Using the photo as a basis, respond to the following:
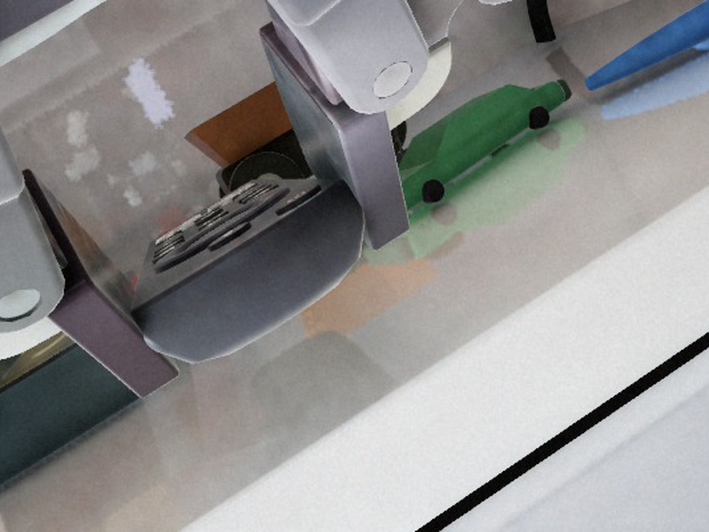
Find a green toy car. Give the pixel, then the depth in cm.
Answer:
[498,124], 27.5 cm

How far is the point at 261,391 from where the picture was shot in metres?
0.183

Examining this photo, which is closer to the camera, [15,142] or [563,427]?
[563,427]

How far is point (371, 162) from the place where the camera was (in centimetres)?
12.4

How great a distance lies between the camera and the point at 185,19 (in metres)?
0.558

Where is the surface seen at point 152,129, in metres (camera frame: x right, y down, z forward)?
(-0.126, -0.085, 0.560)

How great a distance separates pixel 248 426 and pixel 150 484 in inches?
0.82

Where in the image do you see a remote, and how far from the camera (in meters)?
(250, 279), 0.127 meters

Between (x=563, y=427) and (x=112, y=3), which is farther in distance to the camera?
(x=112, y=3)

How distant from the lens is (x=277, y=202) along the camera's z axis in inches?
6.12

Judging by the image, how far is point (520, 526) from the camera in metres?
0.137

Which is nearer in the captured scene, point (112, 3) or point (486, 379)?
point (486, 379)

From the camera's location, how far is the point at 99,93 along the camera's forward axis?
551mm

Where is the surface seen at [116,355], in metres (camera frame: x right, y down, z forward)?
(-0.033, 0.013, 0.126)

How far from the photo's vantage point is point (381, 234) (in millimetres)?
141

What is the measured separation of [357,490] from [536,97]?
17.5cm

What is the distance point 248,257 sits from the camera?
0.126 m

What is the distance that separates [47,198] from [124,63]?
0.462 meters

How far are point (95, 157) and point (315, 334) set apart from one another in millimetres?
392
